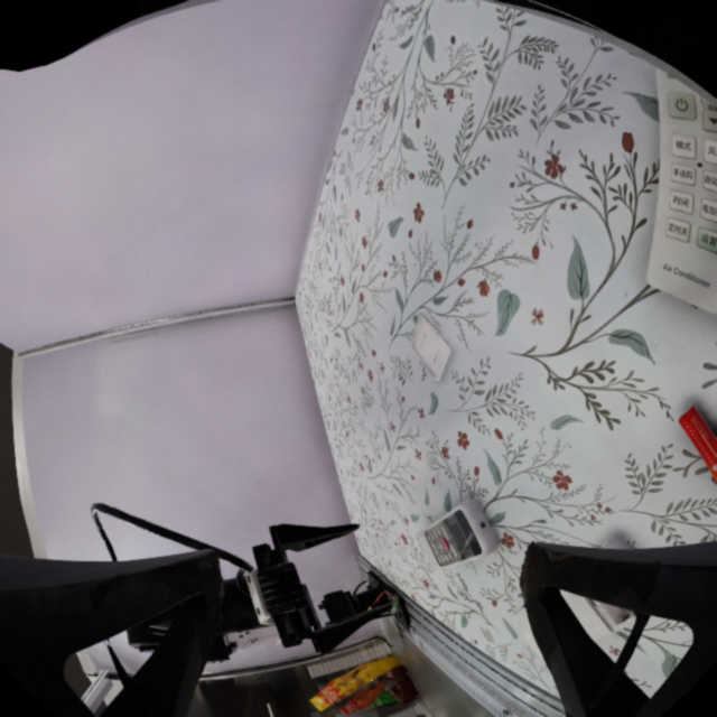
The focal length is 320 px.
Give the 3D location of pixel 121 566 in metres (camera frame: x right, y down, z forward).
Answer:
(-0.042, 0.037, 0.038)

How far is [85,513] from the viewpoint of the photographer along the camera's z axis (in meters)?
0.58

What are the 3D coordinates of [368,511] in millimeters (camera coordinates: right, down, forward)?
(18, 295, 575)

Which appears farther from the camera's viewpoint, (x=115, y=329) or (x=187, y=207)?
(x=115, y=329)

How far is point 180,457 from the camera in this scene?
0.71 metres

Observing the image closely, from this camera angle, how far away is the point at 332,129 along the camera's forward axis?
40.4 cm

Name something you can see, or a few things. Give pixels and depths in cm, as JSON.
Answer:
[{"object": "dark red packet", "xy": [396, 689], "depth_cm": 50.8}]

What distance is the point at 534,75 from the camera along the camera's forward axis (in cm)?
11.3

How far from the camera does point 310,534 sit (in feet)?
0.87

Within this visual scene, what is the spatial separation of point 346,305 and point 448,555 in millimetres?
362

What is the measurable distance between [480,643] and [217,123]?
29.17 inches

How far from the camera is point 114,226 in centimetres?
42.5

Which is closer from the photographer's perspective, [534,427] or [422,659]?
[534,427]

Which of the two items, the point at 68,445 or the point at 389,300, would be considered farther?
the point at 68,445

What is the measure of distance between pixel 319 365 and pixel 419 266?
47.4 cm

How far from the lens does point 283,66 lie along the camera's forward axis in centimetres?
27.9

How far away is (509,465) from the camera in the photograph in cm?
20.9

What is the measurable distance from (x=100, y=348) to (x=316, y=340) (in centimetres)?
64.5
